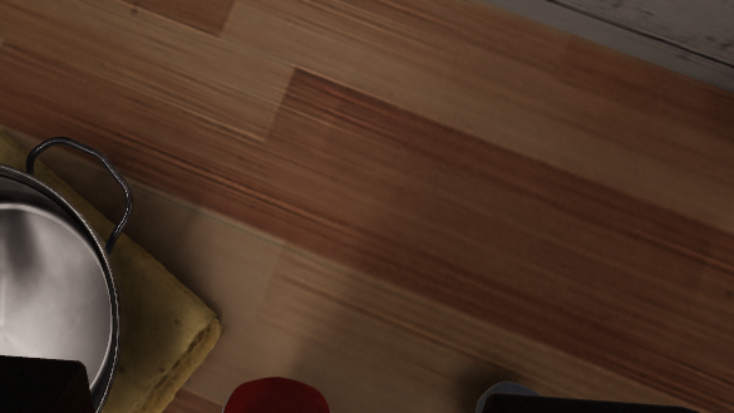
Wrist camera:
Question: What's the distance from my viewpoint to the spot at pixel x=94, y=153? Answer in cm. Reply in plain English.
Answer: 14.5 cm or so.

Question: what depth is the spot at pixel x=152, y=354 at
Answer in cm. Reply in plain English.
Answer: Roughly 16.7 cm from the viewpoint.

Question: What is the depth value of the spot at pixel x=43, y=333? Answer in cm. Reply in plain English.
Answer: The spot at pixel x=43, y=333 sits about 16.0 cm away.

Question: I need to know: is the spot at pixel x=161, y=324 over 10 cm from the camera?
Answer: yes

Question: What is the distance between the camera and the spot at pixel x=15, y=271? Answer in cm. Reply in plain English.
Answer: Roughly 16.1 cm from the viewpoint.

